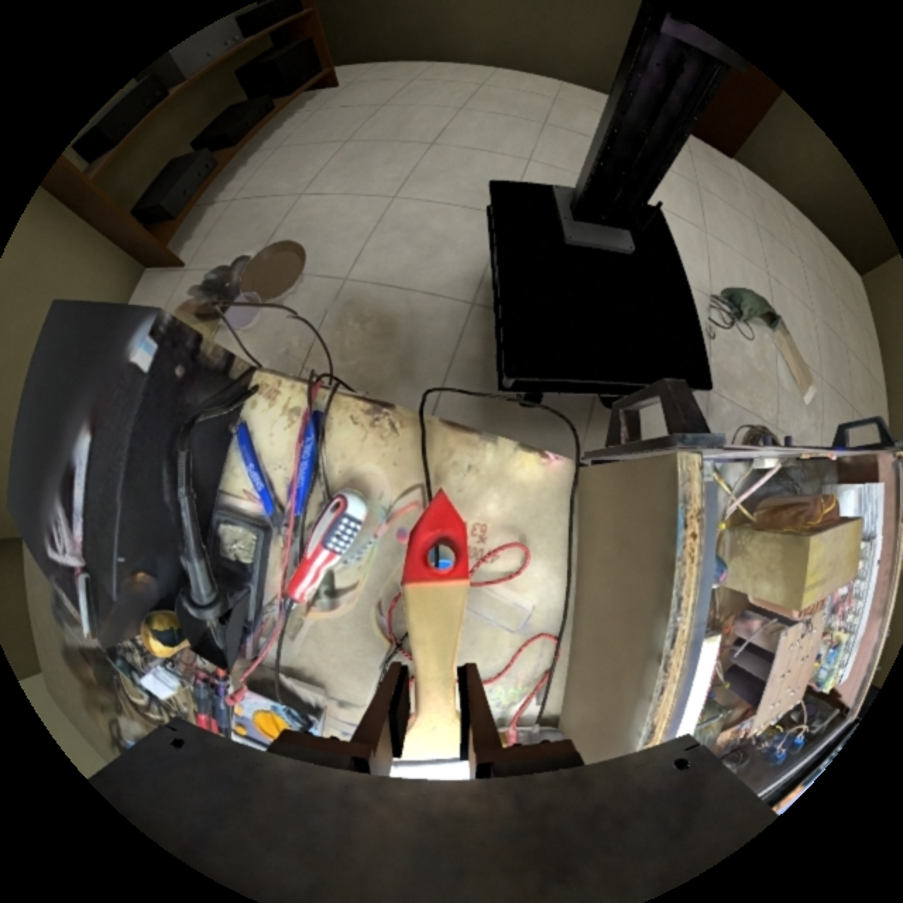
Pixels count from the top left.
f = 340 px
<question>How far past the fingertips, in the pointing direction, is the soldering iron at x=210, y=594? (Unit: inches)</question>
<answer>3.5</answer>
<question>Looking at this frame, how far are the fingertips from the blue-handled pliers at x=251, y=467? (Unit: inches)</question>
<answer>9.6</answer>
<question>In this wrist-cam shot, is the soldering iron at x=210, y=594 right of the fingers?</question>
<answer>nope</answer>
